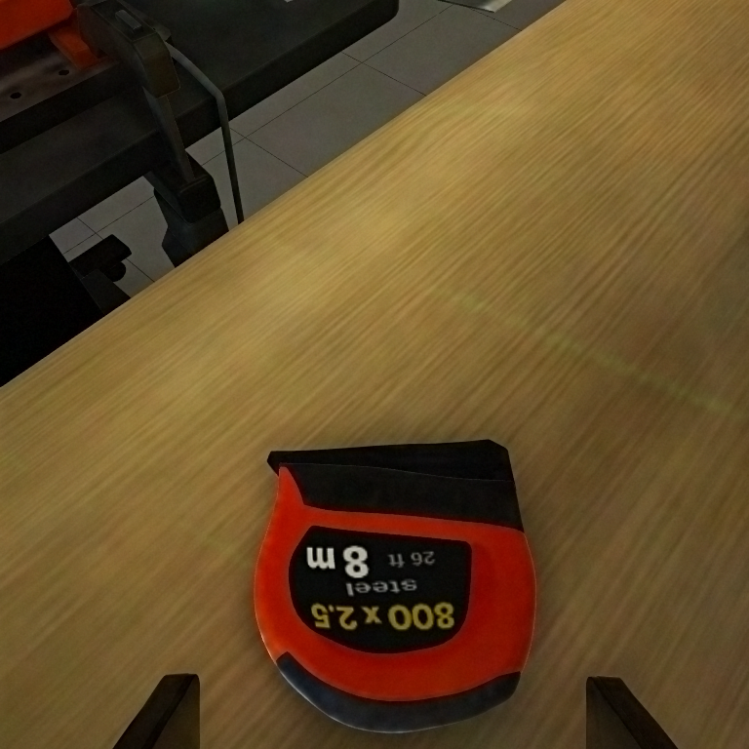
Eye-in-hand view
**Question:** Should the gripper go up or down in the onboard camera view so it's aimed squarely at the surface at <62, 41>?
**Answer:** up

**Question:** Should the gripper go up or down in the onboard camera view so it's aimed squarely at the surface at <411, 532>?
**Answer:** up

**Question:** Should the gripper go up or down in the onboard camera view so it's aimed squarely at the surface at <619, 91>?
**Answer:** up

**Question:** Project the fingertip-to-surface at <62, 41> vector onto the approach axis: how long is it?
**Answer:** 13.4 cm

**Question:** Sideways, where's the surface at <411, 532> compared to the fingertips?
**Answer:** right 0.6 cm

**Question:** How far is the surface at <619, 91> laterally from where the fingertips are?
**Answer:** right 14.2 cm

